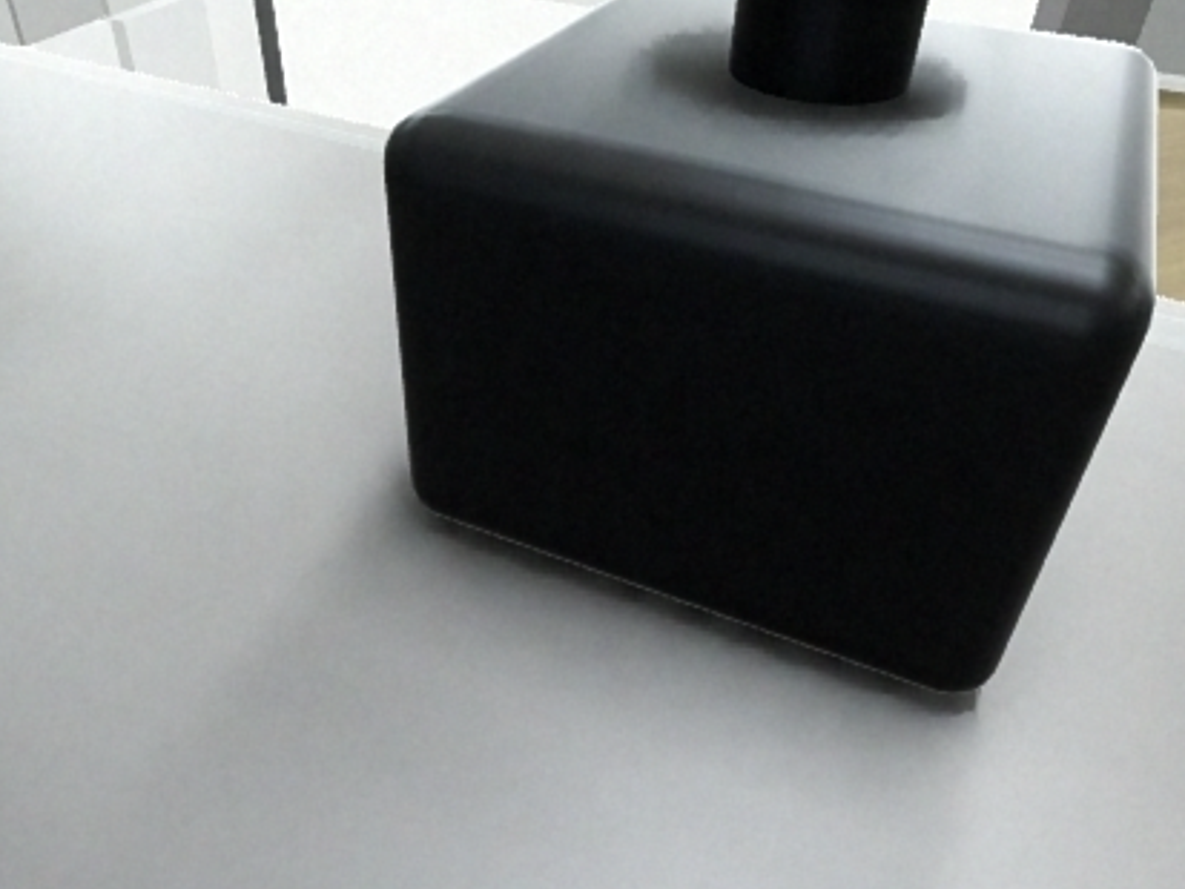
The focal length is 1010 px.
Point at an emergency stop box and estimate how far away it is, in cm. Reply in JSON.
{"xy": [899, 253], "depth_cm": 9.1}
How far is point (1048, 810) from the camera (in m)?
0.11
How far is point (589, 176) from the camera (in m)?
0.10
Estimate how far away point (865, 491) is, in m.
0.11
